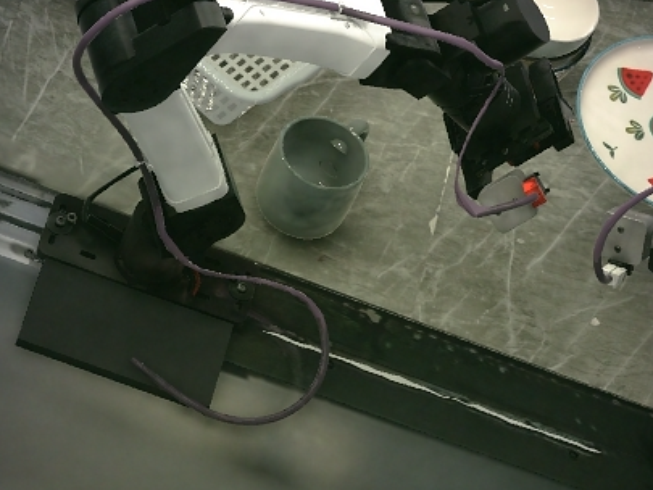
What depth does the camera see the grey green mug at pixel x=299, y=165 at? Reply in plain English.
About 3.11 metres from the camera.
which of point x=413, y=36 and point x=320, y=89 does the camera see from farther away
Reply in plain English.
Point x=320, y=89, I'd say.
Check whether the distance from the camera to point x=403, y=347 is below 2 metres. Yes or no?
no
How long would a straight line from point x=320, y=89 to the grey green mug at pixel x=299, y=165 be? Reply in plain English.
About 0.11 metres, straight-line.
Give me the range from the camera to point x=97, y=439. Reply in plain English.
Around 2.88 metres.
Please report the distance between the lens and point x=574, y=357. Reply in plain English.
Point x=574, y=357 sits about 3.09 metres away.
